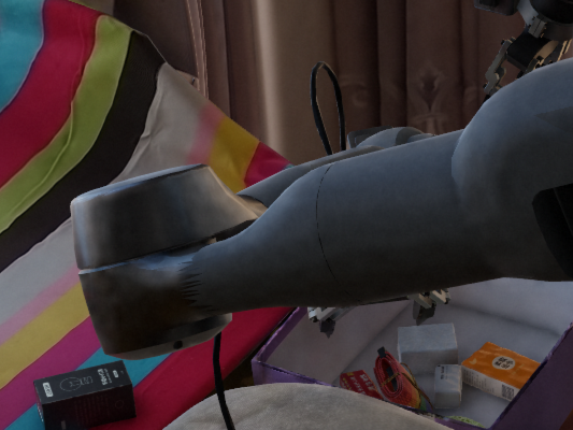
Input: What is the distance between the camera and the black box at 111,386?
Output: roughly 172 centimeters
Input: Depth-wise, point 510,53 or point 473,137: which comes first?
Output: point 473,137
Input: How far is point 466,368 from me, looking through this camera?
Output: roughly 192 centimeters
